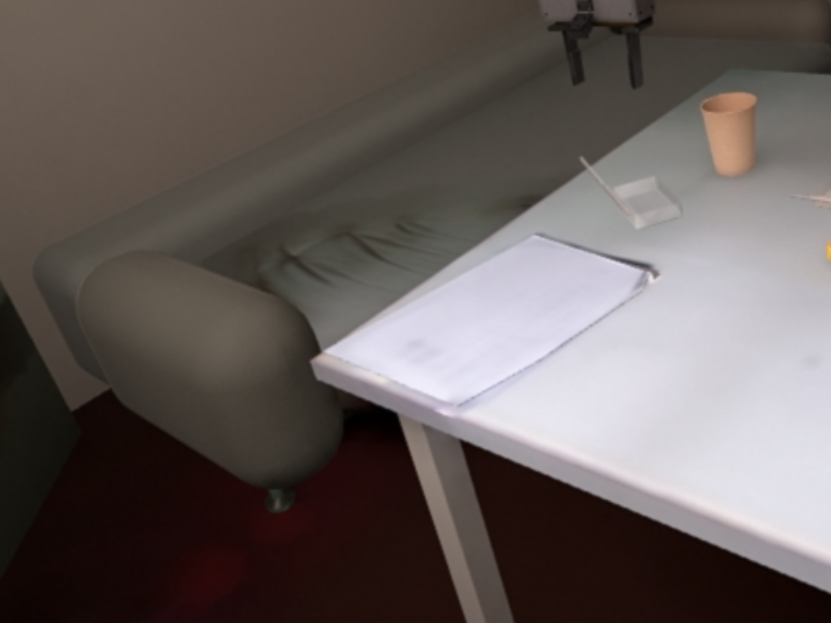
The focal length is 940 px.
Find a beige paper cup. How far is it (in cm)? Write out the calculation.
Location: (729, 152)
Edges: (728, 92), (728, 176)
Apparent size = 176 − 92 = 84 px
Real size ≈ 11.4 cm
Depth = focal length × real size ÷ apparent size = 940 × 11.4 ÷ 84 = 127.6 cm
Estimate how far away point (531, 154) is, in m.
2.394
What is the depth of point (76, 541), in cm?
203.7
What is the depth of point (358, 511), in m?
1.942
